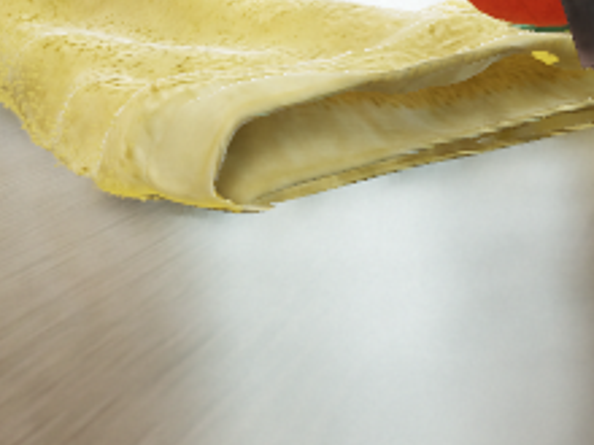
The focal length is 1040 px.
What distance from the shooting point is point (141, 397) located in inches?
4.72

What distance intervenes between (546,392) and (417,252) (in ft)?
0.163

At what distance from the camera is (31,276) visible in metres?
0.164

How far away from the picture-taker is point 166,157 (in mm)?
193

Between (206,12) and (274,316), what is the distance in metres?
0.154

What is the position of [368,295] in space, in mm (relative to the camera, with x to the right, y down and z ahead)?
(10, 10, 141)

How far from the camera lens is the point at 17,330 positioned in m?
0.143

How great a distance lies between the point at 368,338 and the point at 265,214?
0.193 feet

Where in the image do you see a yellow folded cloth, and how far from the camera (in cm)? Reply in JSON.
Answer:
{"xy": [117, 33], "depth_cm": 27.7}

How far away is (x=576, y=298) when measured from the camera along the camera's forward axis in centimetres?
13.2

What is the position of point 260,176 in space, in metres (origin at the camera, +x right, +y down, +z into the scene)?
(-0.006, -0.008, 0.192)

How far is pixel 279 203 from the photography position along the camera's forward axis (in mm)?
188

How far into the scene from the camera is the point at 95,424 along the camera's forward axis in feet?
0.378

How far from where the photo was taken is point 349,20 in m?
0.253
